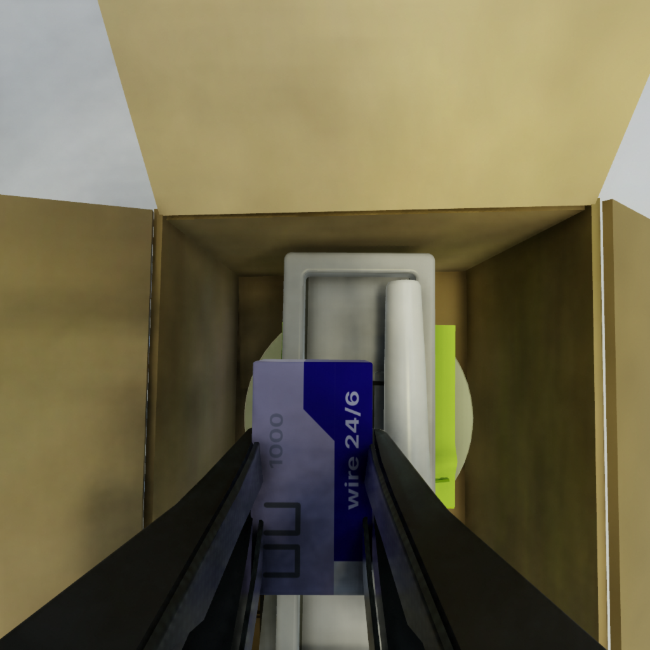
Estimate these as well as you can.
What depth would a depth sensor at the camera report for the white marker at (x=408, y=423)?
It's about 0.130 metres away.
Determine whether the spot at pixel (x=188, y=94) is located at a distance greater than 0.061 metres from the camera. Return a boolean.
True
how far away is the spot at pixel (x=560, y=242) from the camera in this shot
It's roughly 0.133 metres from the lens.
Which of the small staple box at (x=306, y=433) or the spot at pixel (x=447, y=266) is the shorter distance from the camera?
The small staple box at (x=306, y=433) sits closer.
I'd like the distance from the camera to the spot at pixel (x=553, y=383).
Estimated at 0.136 metres.
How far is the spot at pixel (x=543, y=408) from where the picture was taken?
The spot at pixel (x=543, y=408) sits about 0.142 metres away.
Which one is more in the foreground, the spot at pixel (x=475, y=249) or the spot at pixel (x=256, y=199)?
Going with the spot at pixel (x=256, y=199).
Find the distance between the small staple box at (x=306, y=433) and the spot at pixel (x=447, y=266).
Best guess: 0.151 metres.
